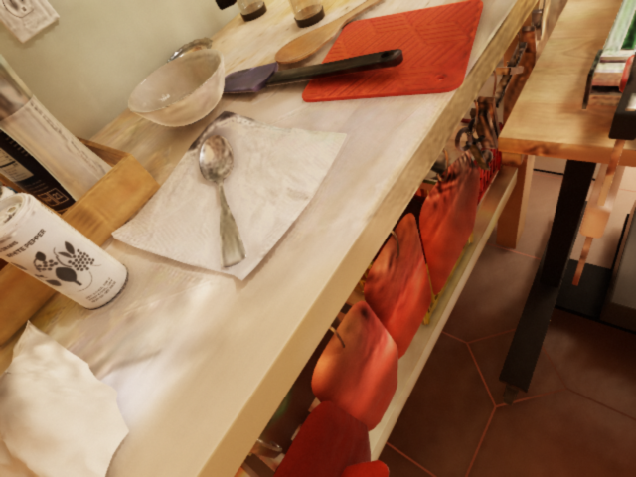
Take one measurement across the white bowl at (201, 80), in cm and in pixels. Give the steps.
True span ≈ 12.3 cm
Opposite edges: (138, 114), (224, 71)
Apparent span = √((224 − 138)² + (114 − 71)²) = 96 px
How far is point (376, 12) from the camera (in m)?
0.544
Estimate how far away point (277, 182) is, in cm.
37.3
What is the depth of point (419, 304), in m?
0.590
